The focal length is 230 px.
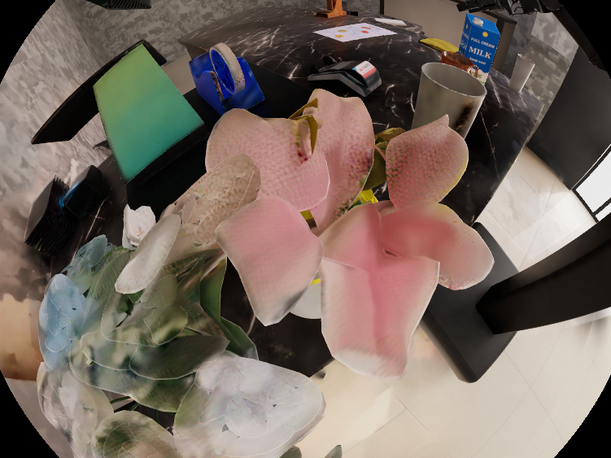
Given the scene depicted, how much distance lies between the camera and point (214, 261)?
0.110 metres

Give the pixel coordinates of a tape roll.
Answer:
[233, 70]

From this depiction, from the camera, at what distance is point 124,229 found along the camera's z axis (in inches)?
3.88

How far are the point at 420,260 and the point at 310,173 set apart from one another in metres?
0.070

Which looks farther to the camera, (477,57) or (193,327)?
(477,57)

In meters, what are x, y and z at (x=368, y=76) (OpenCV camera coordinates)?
(0.132, -0.322, 0.406)

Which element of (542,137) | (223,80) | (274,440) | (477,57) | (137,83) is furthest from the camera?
(542,137)

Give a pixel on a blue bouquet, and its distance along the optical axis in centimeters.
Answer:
(133, 330), 8.4 centimeters

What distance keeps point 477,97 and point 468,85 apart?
2.97 inches

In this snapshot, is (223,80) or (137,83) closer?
(137,83)

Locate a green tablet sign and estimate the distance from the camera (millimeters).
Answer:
(138, 102), 226 millimeters

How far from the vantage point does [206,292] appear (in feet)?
0.332

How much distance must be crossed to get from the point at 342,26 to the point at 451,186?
107.9cm

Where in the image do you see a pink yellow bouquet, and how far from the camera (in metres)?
[300,265], 0.087 metres

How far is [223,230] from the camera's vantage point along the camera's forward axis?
0.081 m

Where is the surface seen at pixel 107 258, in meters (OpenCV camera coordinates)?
(-0.126, 0.019, 0.110)

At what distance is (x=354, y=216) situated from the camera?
4.83 inches

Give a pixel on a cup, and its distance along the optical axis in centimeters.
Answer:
(521, 75), 39.1 centimeters

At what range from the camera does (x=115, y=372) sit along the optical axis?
81 millimetres

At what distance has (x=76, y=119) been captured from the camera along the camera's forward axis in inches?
8.76

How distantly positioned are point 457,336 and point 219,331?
0.997m

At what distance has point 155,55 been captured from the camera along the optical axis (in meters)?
0.251
